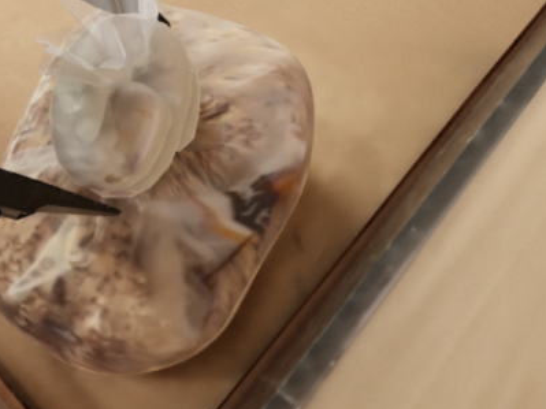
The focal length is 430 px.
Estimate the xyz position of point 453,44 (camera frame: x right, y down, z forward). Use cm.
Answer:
(17.4, -15.7, 42.6)

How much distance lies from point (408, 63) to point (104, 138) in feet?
1.091

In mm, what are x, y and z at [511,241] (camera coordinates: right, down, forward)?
(98, 14, 193)

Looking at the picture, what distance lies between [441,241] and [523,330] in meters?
0.124

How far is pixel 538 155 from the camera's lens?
0.790 feet

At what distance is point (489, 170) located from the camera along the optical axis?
0.291 metres

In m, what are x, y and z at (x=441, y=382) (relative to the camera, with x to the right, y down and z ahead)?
(0.055, 0.059, 0.158)

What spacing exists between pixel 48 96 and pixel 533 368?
0.819ft

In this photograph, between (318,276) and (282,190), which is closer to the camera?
(282,190)

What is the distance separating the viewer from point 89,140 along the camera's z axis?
163 mm

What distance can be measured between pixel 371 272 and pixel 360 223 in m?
0.084

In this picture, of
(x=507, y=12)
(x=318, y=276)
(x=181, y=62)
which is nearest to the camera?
(x=181, y=62)

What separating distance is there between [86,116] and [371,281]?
190 mm

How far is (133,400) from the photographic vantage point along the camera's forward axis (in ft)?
0.944

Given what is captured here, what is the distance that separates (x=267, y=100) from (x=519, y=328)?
160 mm

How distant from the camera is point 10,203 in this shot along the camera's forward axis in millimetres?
137

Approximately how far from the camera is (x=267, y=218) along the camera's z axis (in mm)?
247

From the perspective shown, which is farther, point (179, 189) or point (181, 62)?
point (179, 189)

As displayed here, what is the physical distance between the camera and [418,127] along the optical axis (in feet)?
1.285

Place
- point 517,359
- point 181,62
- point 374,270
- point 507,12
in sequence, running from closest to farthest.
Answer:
point 517,359 < point 181,62 < point 374,270 < point 507,12

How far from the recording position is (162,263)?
0.215m

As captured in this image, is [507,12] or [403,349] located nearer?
[403,349]

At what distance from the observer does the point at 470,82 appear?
1.367ft
